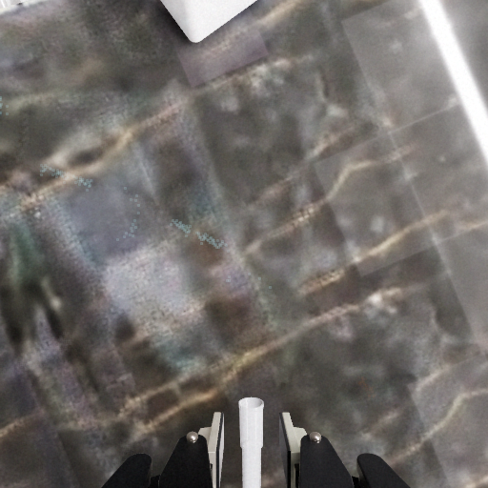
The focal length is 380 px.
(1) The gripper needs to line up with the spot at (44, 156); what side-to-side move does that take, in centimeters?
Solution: 11.7 to the left
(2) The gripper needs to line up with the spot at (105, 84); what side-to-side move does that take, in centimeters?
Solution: 8.3 to the left
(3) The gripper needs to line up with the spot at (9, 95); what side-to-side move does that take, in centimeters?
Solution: 13.3 to the left
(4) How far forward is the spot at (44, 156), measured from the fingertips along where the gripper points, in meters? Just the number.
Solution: 0.018
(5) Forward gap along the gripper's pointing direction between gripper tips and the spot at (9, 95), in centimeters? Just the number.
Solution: 1.1
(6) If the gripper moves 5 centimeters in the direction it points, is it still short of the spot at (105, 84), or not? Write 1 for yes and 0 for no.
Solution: 0
